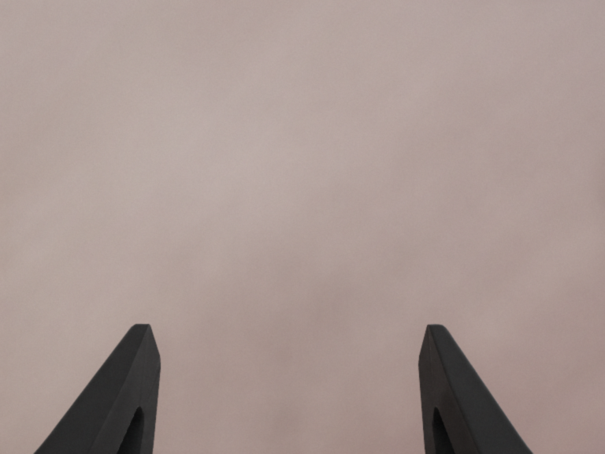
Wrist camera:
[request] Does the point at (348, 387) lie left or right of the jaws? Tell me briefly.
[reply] Hmm, right.
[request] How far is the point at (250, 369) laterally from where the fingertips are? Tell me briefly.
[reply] About 1.5 centimetres left, I think.
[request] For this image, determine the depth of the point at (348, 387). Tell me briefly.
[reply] Depth: 20.7 centimetres.
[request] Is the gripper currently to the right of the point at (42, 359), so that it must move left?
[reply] Yes
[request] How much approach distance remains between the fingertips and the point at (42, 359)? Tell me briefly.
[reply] Around 4.3 centimetres forward.
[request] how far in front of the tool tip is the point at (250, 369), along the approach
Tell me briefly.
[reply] It's 4.1 centimetres.
